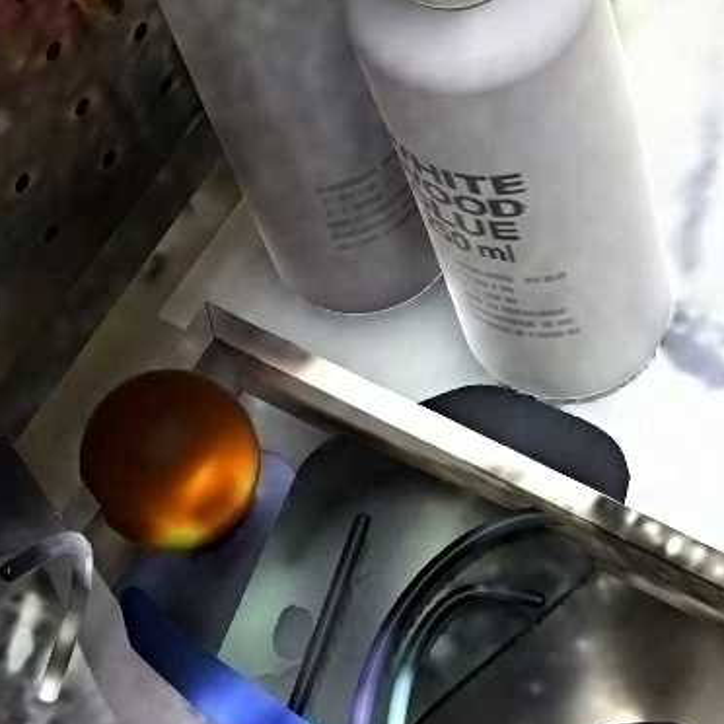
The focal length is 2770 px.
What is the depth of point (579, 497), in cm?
60.9
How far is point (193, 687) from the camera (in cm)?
58.0
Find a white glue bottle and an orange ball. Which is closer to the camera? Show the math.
White glue bottle: at (475, 143), depth ≈ 55.6 cm
Orange ball: at (158, 448), depth ≈ 62.2 cm
Comparison: 55.6 < 62.2
Answer: white glue bottle
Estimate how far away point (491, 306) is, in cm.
62.3
